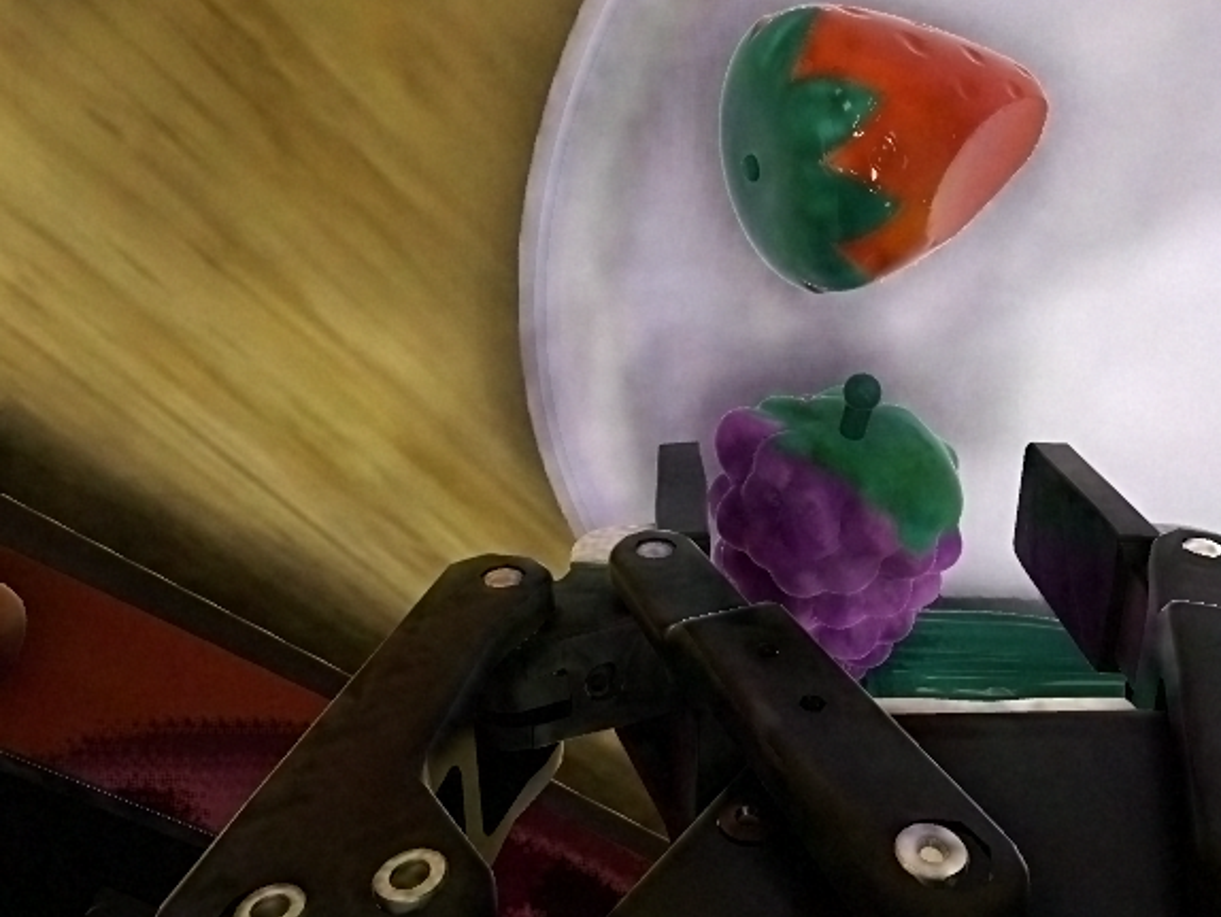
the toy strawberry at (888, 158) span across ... 1.9 inches
